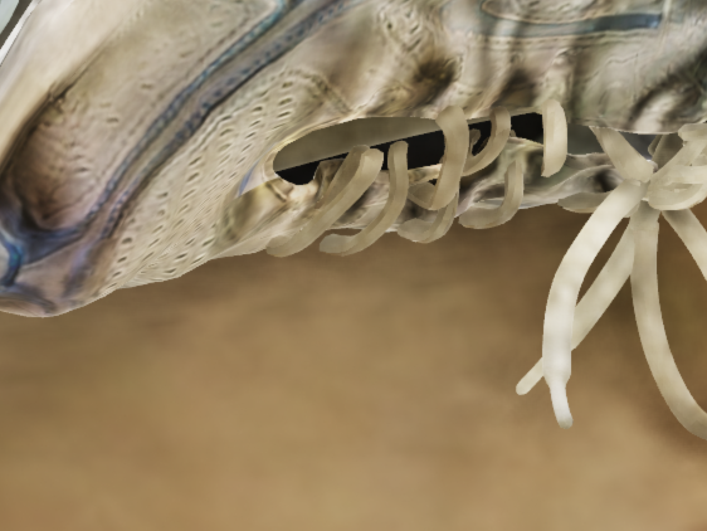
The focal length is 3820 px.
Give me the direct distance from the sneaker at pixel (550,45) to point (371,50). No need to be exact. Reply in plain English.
I'd say 5 centimetres.
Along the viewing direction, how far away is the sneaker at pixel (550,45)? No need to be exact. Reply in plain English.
The depth is 78 centimetres.
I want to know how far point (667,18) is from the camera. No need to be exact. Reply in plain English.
Roughly 79 centimetres.
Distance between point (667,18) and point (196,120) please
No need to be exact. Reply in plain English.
Best guess: 12 centimetres.
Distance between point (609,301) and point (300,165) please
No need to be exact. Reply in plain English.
Close to 7 centimetres.
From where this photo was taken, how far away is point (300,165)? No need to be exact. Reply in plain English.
The depth is 82 centimetres.
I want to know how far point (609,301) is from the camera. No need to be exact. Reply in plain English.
Maybe 80 centimetres.
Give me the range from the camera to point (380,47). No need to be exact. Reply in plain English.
It's about 74 centimetres away.
